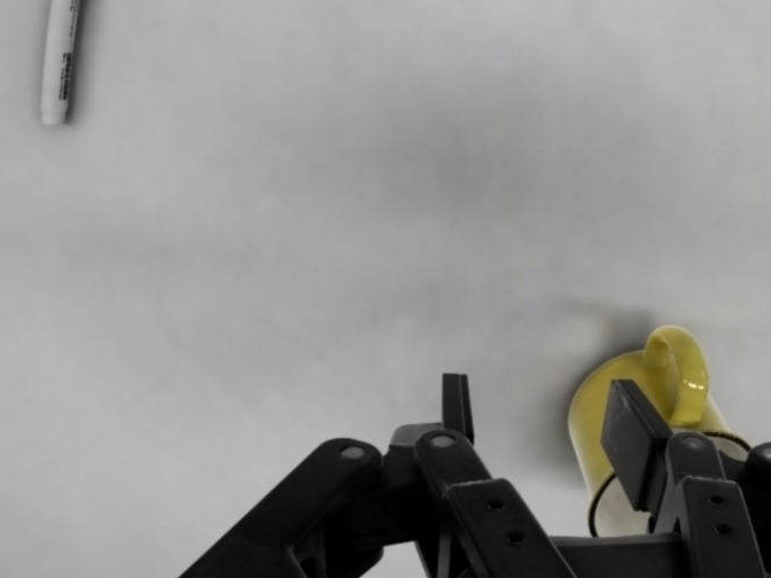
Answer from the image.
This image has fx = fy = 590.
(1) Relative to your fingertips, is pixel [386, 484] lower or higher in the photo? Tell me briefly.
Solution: In the photo, pixel [386, 484] appears lower than the fingertips.
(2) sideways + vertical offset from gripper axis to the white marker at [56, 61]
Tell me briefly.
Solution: Move 21.9 cm to the left and 12.7 cm up.
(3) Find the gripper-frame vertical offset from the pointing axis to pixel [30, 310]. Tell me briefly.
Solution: You'd move 1.7 cm down.
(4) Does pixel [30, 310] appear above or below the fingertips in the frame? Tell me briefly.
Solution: In the frame, pixel [30, 310] is above the fingertips.
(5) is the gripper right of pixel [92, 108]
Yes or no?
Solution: yes
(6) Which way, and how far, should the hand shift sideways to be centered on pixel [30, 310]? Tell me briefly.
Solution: It comes to 28.9 cm to the left.
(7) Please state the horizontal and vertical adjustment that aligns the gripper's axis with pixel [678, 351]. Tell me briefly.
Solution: Go 8.8 cm to the right and 1.8 cm down.
